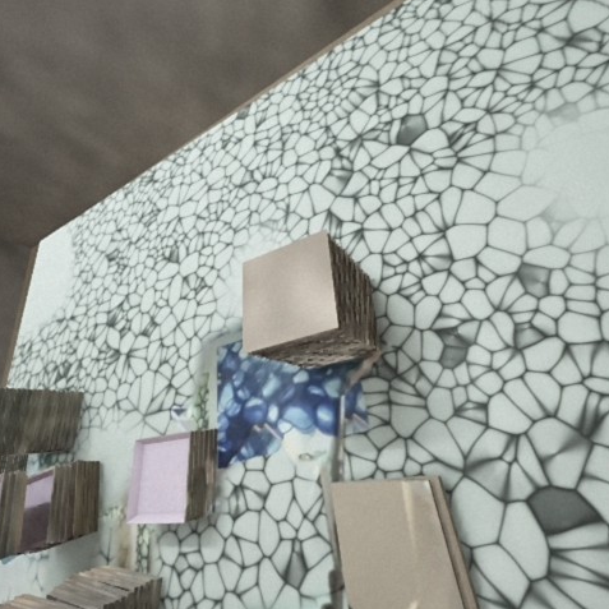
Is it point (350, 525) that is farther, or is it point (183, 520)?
point (183, 520)

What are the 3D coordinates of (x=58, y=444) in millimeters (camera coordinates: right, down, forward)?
(-399, 242, 597)

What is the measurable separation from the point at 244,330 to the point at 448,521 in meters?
0.259

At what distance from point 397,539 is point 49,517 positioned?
485 mm

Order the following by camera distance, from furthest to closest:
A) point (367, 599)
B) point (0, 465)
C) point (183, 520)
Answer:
point (0, 465) → point (183, 520) → point (367, 599)

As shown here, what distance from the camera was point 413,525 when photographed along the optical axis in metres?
0.250

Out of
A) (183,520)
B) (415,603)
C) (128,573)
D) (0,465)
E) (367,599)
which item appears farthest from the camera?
(0,465)

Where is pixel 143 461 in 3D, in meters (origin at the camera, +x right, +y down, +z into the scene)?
(-0.208, 0.218, 0.459)

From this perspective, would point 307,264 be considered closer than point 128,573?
Yes

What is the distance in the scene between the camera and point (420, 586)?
0.761ft

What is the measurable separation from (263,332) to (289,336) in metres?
0.030

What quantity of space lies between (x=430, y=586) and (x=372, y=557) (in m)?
0.055

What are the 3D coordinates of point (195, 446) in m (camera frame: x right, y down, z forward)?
(-0.129, 0.183, 0.416)

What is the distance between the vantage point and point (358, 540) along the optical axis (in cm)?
27.3

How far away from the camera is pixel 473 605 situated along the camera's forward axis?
211 millimetres

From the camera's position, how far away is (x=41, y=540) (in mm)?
483

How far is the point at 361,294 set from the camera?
33.8cm

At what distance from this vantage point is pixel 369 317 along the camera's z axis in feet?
1.108

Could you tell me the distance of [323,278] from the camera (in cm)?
27.9

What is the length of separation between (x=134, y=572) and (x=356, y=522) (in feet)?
1.136

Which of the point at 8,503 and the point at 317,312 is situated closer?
the point at 317,312

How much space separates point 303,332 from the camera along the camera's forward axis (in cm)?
27.3

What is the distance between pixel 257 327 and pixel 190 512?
25.7 centimetres
